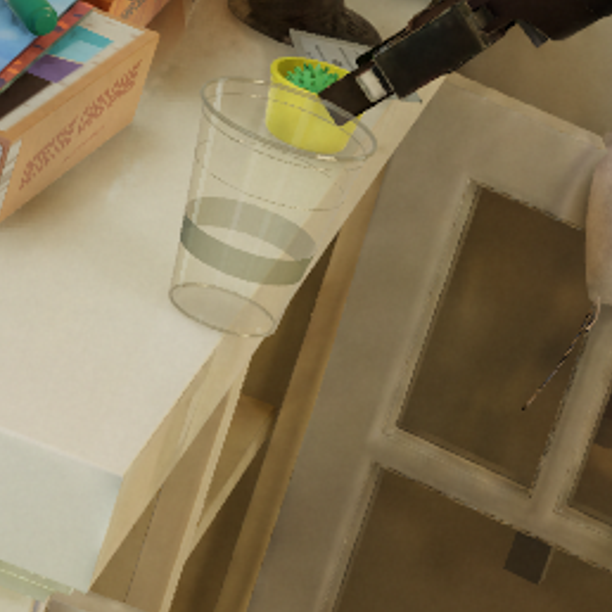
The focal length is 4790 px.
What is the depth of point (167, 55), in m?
2.674
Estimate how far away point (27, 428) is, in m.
2.136
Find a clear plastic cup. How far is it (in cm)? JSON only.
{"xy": [290, 162], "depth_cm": 226.8}
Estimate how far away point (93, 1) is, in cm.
256.1
